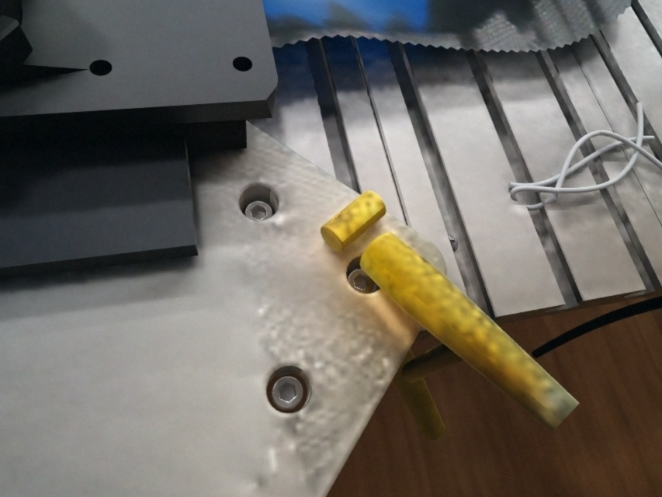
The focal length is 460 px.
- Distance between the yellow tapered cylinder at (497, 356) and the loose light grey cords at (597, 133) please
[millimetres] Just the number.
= 142
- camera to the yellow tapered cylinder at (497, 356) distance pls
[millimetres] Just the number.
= 121
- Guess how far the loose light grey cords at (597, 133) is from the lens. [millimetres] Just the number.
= 208
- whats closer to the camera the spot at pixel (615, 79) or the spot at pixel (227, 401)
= spot at pixel (227, 401)
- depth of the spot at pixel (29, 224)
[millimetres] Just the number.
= 133
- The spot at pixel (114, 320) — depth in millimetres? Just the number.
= 136
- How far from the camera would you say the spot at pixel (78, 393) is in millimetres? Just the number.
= 127
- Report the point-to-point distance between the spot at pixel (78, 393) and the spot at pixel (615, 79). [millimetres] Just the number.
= 290
